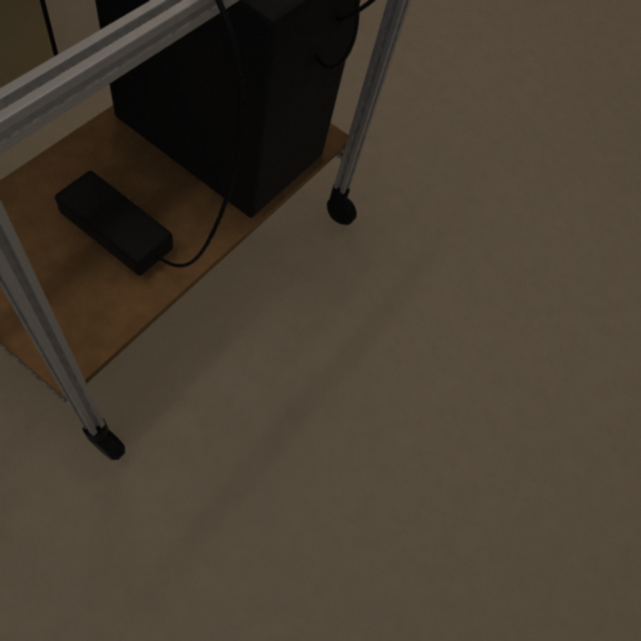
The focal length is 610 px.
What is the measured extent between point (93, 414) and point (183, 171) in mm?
341

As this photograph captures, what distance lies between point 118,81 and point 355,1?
0.410 metres

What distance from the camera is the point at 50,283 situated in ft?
2.380

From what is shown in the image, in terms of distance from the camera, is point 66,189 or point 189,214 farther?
point 189,214

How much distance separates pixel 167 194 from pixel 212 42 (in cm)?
24.1

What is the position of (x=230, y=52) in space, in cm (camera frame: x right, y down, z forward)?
(-8.9, -26.7, 61.2)

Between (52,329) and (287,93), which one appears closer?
(52,329)

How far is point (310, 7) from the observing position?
0.586 metres

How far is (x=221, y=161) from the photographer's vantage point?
75.9 centimetres

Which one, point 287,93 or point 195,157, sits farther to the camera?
point 195,157

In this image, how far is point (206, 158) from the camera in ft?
2.547

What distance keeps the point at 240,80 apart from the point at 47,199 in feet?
1.504

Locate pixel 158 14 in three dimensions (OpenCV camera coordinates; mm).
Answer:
(-105, -197, 396)

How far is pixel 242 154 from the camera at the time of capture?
72.1 centimetres

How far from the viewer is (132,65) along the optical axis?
15.21 inches

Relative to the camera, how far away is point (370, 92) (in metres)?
0.803

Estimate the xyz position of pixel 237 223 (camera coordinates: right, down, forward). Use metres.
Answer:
(-0.109, -0.128, 0.808)

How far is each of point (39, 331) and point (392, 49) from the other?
0.531 m

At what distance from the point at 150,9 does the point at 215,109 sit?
1.010 feet

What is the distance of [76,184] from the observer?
0.750 metres

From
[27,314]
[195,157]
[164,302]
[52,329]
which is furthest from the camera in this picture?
[195,157]

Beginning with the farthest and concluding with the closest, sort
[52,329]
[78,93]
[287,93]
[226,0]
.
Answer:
[287,93] → [52,329] → [226,0] → [78,93]

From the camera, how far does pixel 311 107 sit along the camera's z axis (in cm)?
73.9
